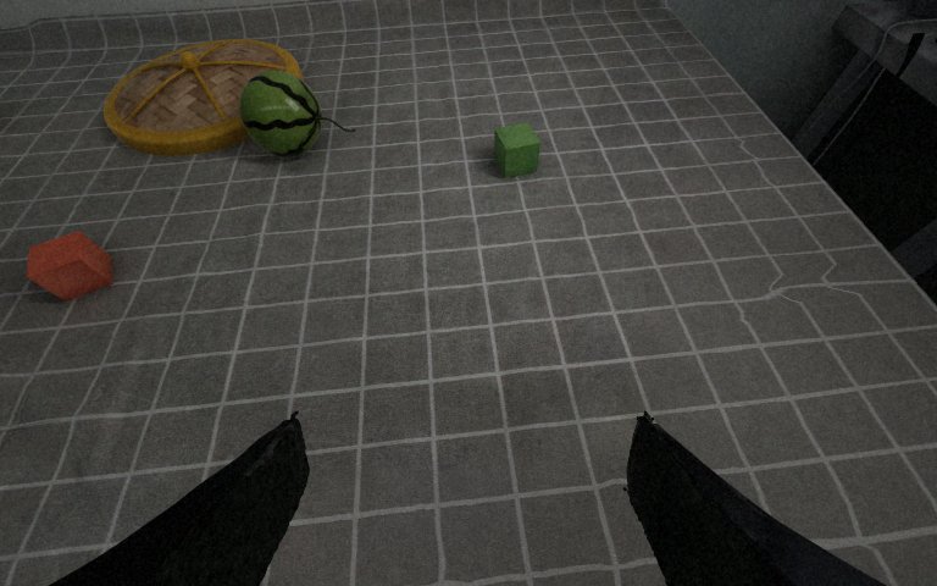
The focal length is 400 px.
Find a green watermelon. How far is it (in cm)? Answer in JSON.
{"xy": [283, 119], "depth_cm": 36.8}
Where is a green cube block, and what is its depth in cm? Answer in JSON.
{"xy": [508, 145], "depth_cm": 36.6}
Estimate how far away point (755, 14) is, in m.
0.628
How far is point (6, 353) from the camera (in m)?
0.297
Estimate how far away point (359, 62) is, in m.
0.524
